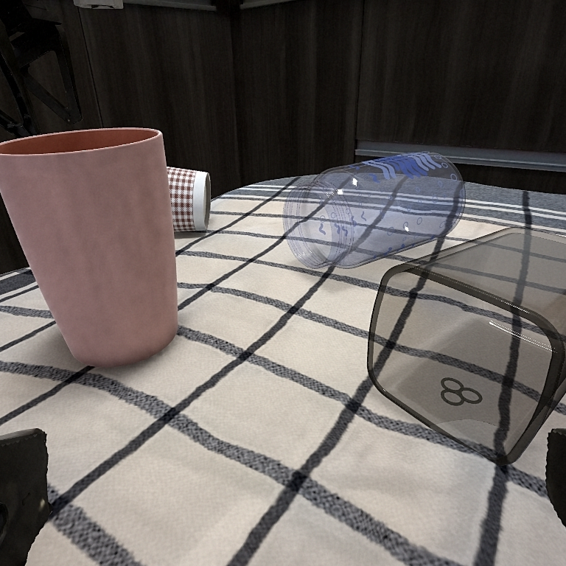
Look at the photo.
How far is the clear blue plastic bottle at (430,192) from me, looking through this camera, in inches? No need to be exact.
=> 11 inches
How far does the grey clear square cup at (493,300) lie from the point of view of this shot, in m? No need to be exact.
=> 0.13 metres
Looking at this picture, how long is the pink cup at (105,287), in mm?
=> 121 millimetres
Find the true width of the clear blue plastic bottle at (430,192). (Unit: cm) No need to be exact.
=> 7 centimetres
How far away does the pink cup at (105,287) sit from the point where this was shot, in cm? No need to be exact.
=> 18 centimetres
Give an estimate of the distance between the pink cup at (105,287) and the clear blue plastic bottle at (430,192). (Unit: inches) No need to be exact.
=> 9 inches
